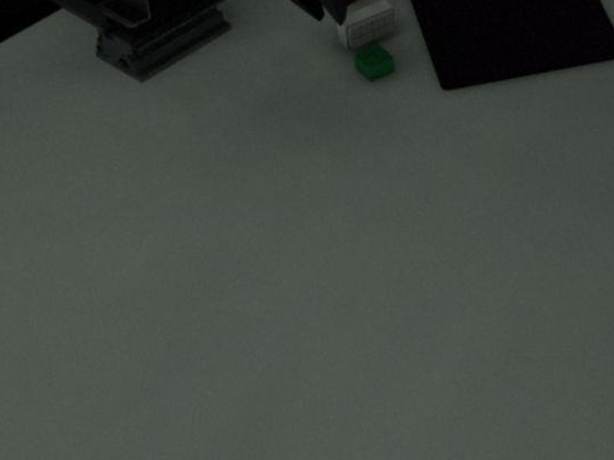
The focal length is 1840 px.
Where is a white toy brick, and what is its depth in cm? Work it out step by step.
Location: (375, 19)
Endpoints: (338, 36), (394, 13)
Size in pixels = sqrt((394 - 338)^2 + (36 - 13)^2) = 61 px
True size ≈ 6.8 cm
Depth = focal length * true size / size in pixels = 1840 * 6.8 / 61 = 205.1 cm
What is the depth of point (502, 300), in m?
1.725
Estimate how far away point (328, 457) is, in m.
1.578
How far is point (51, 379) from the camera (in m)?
1.662
